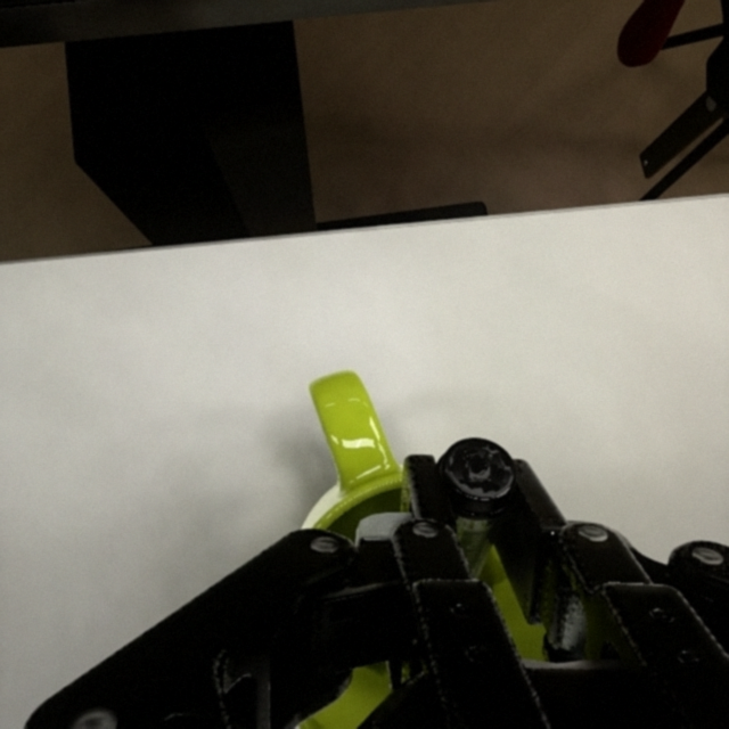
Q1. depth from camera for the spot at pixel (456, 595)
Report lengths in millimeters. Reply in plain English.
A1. Looking through the camera, the spot at pixel (456, 595) is about 98 mm away.

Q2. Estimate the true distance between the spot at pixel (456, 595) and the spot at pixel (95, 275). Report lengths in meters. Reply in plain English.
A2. A straight line from the spot at pixel (456, 595) to the spot at pixel (95, 275) would be 0.237 m long.

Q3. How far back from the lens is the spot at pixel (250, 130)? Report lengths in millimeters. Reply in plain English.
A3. Seen from the camera, the spot at pixel (250, 130) lies at a depth of 548 mm.

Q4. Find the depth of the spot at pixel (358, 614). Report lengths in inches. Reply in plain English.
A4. The camera sees the spot at pixel (358, 614) at a depth of 4.6 in.

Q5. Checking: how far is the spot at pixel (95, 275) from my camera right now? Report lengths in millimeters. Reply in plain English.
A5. The estimated depth of the spot at pixel (95, 275) from the camera is 288 mm.

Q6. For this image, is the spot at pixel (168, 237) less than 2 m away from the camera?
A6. Yep.

